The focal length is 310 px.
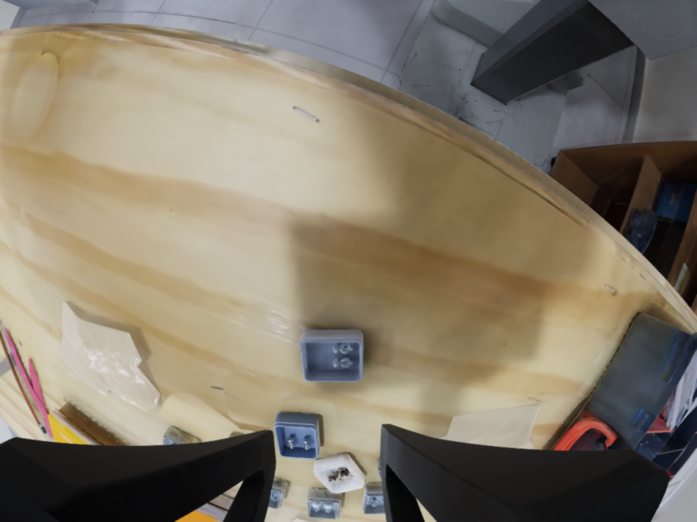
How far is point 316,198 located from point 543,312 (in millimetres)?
113

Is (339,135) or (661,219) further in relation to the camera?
(661,219)

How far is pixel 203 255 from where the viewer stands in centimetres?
11.6

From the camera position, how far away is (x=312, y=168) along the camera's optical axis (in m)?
0.108

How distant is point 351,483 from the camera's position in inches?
5.54

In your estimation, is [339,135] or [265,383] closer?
[339,135]

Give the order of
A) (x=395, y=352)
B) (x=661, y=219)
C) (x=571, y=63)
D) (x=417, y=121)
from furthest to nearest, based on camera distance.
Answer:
(x=661, y=219) > (x=571, y=63) > (x=395, y=352) > (x=417, y=121)

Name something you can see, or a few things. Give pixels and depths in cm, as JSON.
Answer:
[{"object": "pink strip", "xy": [39, 404], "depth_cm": 14.5}, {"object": "white box", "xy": [335, 474], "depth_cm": 13.8}, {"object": "earring box", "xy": [324, 350], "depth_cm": 12.3}]

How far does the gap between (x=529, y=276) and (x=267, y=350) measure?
11.9cm

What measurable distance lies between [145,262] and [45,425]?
0.247m

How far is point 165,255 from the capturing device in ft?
0.382

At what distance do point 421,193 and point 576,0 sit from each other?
19.47 inches

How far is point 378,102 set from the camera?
10.2cm

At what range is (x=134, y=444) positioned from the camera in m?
0.148

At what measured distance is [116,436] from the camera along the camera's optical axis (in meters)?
0.147

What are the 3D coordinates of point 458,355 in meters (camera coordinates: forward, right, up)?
(0.126, 0.049, -0.042)

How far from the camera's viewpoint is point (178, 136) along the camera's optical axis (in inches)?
4.12

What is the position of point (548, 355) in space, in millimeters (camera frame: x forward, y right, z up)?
(127, 101, -48)
